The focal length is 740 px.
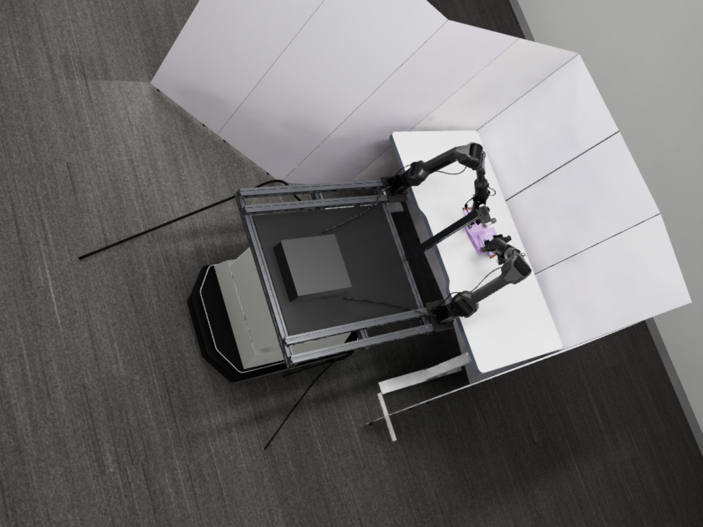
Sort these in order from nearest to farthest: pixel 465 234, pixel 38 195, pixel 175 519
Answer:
pixel 175 519, pixel 38 195, pixel 465 234

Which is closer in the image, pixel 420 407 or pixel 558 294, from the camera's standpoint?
pixel 558 294

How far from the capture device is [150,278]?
333.8cm

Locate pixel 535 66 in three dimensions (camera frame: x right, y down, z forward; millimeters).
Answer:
(829, -888, 3348)

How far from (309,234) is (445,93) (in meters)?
0.98

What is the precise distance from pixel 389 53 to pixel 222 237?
1217 millimetres

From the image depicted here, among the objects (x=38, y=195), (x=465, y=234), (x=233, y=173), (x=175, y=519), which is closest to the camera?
(x=175, y=519)

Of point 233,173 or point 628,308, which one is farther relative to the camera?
point 233,173

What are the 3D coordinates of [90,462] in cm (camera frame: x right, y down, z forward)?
(-102.4, 78.1, 291.5)

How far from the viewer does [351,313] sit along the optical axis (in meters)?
2.97

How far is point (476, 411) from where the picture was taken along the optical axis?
4103mm

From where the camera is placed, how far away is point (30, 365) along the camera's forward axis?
292.6 centimetres

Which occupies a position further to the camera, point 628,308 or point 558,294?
point 558,294

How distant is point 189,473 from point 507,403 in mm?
1945

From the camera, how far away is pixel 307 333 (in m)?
2.80

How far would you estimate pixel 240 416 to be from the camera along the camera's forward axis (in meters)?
3.33

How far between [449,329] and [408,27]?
6.086 feet

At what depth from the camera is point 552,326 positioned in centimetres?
361.0

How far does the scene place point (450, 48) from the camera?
3058 millimetres

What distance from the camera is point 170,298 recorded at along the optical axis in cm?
335.8

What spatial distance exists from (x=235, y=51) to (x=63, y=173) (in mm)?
942

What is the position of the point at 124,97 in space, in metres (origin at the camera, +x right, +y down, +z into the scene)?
(-1.107, -0.809, 3.619)

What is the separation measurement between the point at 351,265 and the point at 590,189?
3.957 feet
